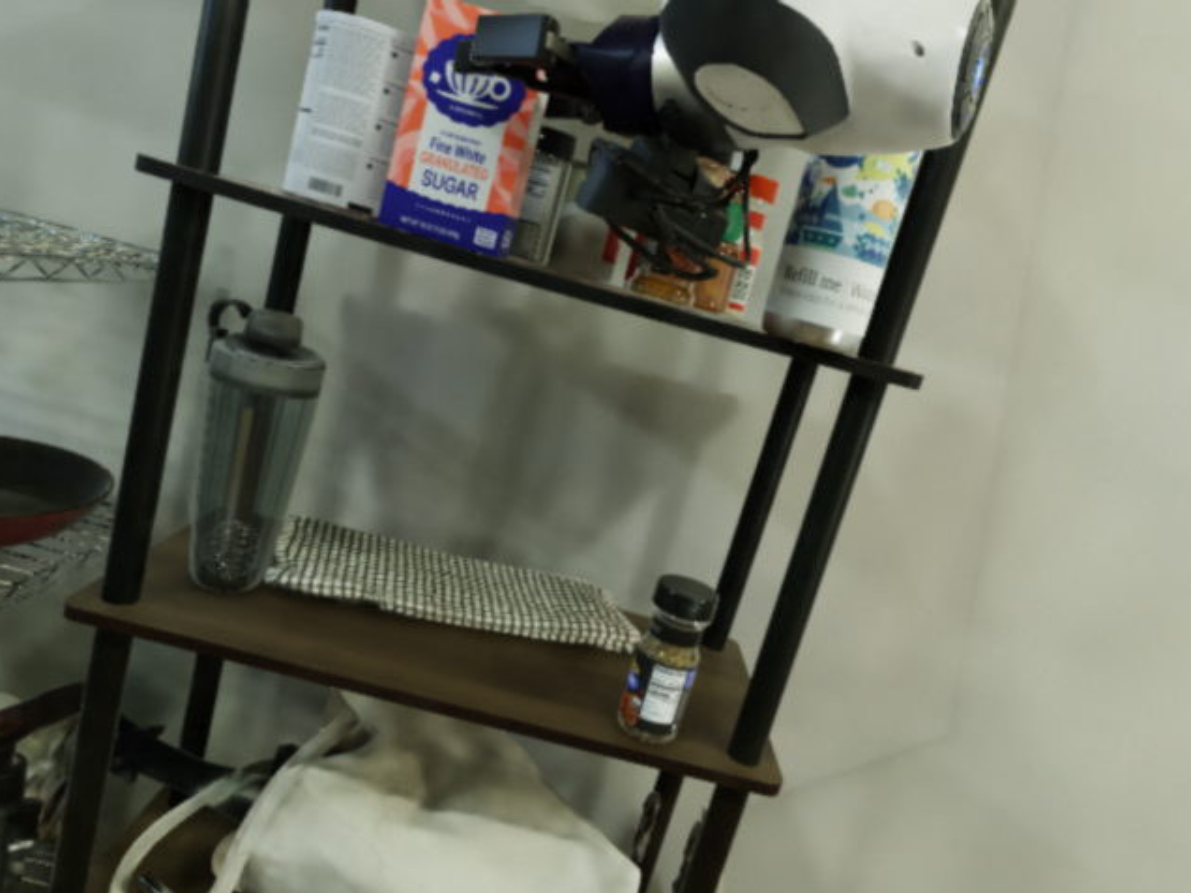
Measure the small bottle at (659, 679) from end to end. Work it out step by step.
True size ≈ 10.9 cm
Edges: (641, 739), (679, 618)
Size in pixels = √((679 - 641)² + (739 - 618)²) = 127 px
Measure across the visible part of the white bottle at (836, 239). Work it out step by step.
True size ≈ 7.5 cm
Edges: (788, 224), (889, 256)
Size in pixels = √((889 - 788)² + (256 - 224)²) = 106 px
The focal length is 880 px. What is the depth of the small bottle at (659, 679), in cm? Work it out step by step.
Depth = focal length × true size / size in pixels = 880 × 10.9 / 127 = 75.5 cm
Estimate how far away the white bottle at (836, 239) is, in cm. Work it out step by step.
Depth = focal length × true size / size in pixels = 880 × 7.5 / 106 = 62.3 cm
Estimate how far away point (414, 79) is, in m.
0.637
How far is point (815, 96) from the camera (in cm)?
41.0
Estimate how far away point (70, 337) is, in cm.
104.7
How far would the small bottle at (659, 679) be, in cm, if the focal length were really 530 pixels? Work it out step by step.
Depth = focal length × true size / size in pixels = 530 × 10.9 / 127 = 45.5 cm
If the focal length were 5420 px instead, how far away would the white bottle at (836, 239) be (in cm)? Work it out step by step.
Depth = focal length × true size / size in pixels = 5420 × 7.5 / 106 = 383.5 cm
